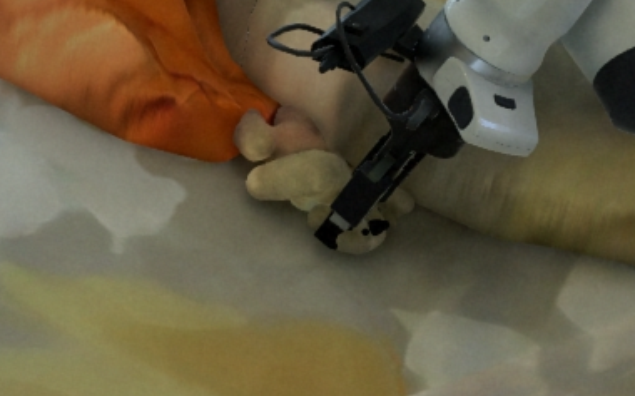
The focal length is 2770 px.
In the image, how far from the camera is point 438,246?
225.5 cm

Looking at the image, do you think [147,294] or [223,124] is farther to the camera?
[223,124]

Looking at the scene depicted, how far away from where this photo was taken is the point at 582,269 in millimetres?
2243

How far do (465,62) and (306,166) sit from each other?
0.192 metres

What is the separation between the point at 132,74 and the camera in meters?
2.277

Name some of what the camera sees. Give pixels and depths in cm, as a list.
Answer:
- orange cloth (87, 5): 227.4 cm
- cream plush bear (316, 177): 223.8 cm

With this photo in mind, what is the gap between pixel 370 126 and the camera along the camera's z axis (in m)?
2.296

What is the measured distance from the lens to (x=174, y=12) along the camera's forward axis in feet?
7.652

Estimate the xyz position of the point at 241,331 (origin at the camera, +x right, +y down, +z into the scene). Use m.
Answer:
(-0.059, 0.103, 2.134)

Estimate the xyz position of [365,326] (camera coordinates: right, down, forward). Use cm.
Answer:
(3.7, 10.0, 216.0)

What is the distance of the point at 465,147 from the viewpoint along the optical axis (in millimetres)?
2249

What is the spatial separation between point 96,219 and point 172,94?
0.435 ft

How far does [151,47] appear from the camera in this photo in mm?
2280

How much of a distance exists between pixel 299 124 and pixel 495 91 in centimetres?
23.7

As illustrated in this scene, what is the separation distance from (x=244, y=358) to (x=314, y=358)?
5.5 cm

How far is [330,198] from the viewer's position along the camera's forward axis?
2264mm
